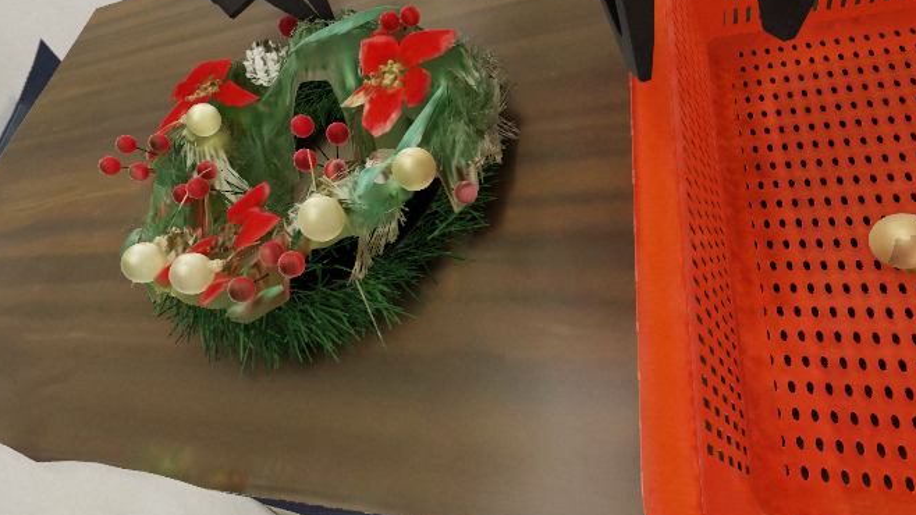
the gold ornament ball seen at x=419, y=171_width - 23 mm
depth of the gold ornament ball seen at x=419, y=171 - 290 mm
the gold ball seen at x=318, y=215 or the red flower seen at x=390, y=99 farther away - The red flower
